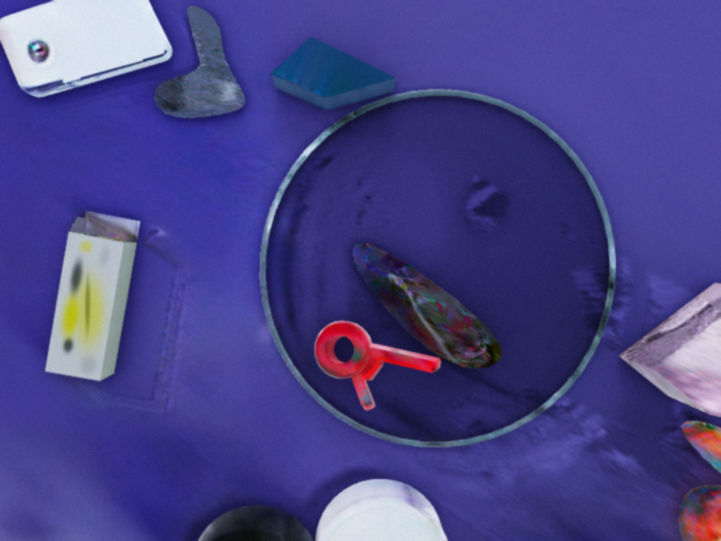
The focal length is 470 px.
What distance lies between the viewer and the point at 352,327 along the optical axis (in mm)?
471

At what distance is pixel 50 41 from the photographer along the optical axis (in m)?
0.467

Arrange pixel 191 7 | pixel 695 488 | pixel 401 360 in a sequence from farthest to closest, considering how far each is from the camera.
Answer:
pixel 695 488 > pixel 191 7 > pixel 401 360

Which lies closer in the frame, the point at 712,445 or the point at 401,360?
the point at 401,360

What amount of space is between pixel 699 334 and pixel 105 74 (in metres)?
0.651

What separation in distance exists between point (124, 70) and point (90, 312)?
249 mm

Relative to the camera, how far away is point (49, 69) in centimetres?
46.8

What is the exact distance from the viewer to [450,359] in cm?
48.5

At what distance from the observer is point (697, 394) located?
1.517 feet

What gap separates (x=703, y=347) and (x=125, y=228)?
59.8cm

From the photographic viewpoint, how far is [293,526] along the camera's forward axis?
0.496 metres

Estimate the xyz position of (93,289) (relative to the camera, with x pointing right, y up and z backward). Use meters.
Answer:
(-0.267, -0.019, -0.467)

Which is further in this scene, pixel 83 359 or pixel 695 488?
pixel 695 488

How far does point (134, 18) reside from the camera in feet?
1.539

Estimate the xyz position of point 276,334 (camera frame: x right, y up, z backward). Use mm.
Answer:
(-87, -67, -484)

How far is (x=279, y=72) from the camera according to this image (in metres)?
0.453

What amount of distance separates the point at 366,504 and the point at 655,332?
1.188 ft
